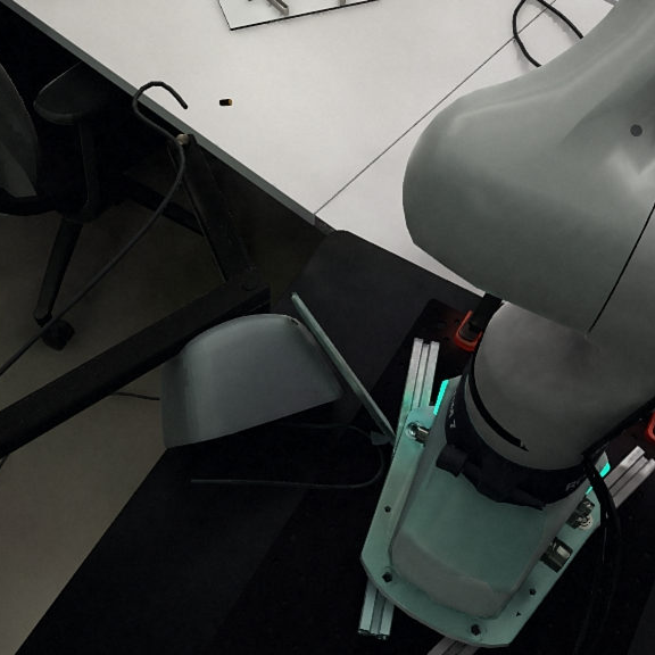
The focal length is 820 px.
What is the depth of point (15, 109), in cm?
132.7
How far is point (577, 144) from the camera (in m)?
0.396
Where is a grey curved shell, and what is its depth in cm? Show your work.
Location: (229, 367)
Edges: (160, 404), (321, 348)
Size in pixels = √((321 − 160)² + (404 − 348)²) = 170 px
Actual size ≈ 15.2 cm
Distance from the camera = focal length × actual size ÷ size in pixels = 820 × 15.2 ÷ 170 = 73.3 cm
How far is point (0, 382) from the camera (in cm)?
179.1
